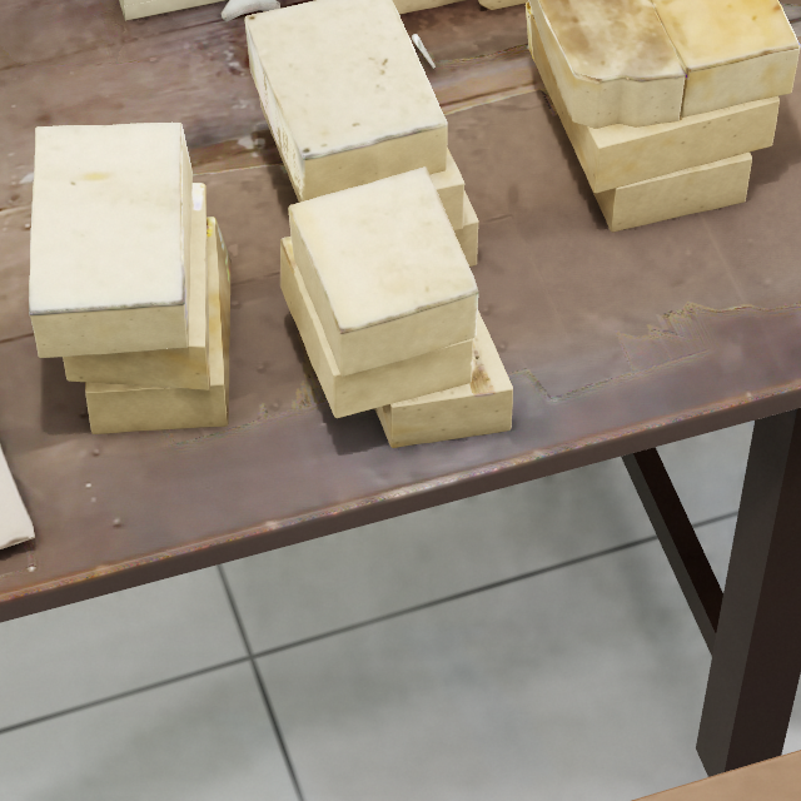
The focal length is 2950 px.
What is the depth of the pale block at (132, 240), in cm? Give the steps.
Actual span: about 9.9 cm
Opposite edges: (31, 240), (190, 240)
Span in pixels = 190 - 31 = 159 px
Distance = focal length * actual span / span in pixels = 2950 * 9.9 / 159 = 183.7 cm
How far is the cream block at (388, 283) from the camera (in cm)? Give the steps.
Actual span: about 11.4 cm
Opposite edges: (356, 186), (413, 356)
Span in pixels = sqrt((413 - 356)^2 + (356 - 186)^2) = 179 px
Distance = focal length * actual span / span in pixels = 2950 * 11.4 / 179 = 187.9 cm
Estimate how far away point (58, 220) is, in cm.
182.5
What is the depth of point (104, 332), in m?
1.809
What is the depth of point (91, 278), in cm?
180.1
